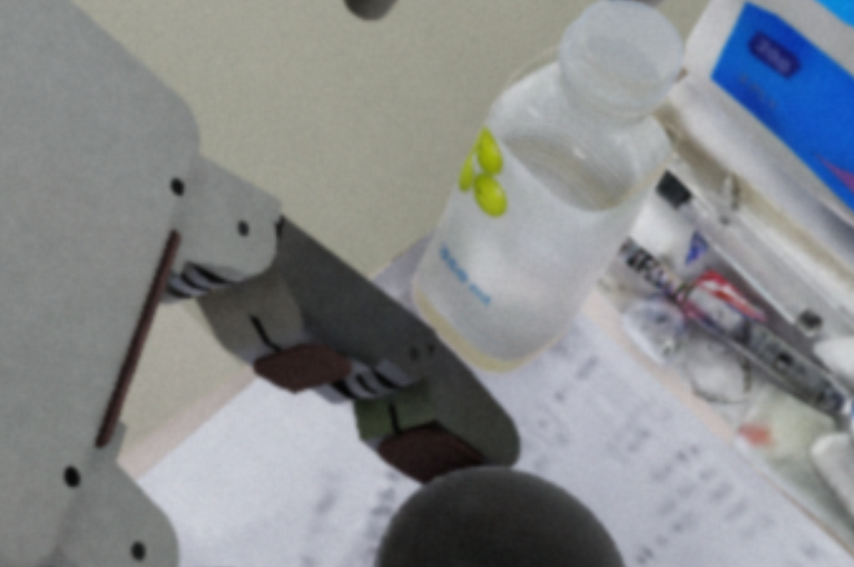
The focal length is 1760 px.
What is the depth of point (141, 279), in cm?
48.3
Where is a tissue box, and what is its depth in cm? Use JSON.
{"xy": [840, 41], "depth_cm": 77.1}
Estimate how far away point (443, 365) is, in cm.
58.7
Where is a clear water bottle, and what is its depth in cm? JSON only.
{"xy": [546, 169], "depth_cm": 62.7}
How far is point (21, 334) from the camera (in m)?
0.443
